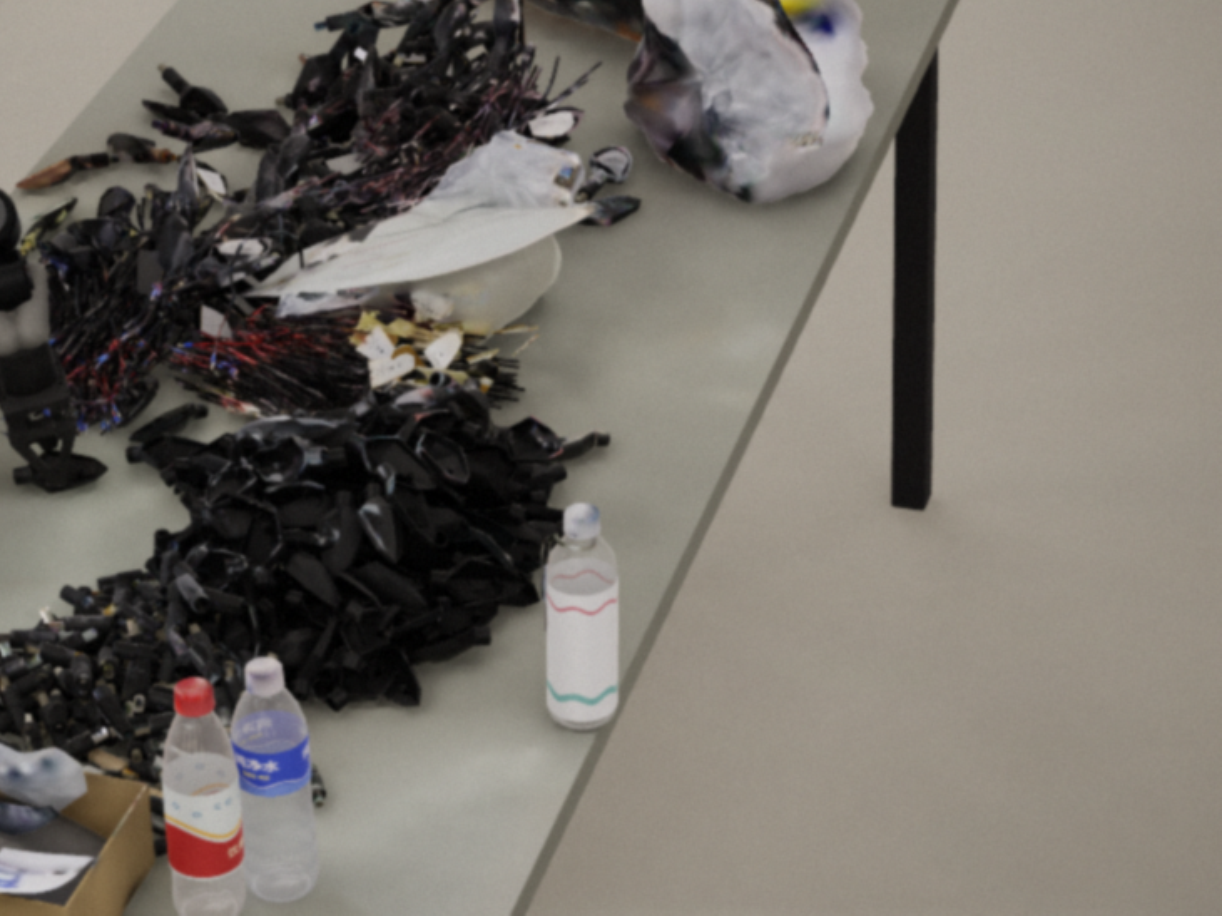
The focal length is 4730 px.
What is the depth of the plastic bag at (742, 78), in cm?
539.2
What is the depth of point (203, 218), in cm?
508.0
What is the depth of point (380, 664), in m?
4.343
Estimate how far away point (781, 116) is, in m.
5.107
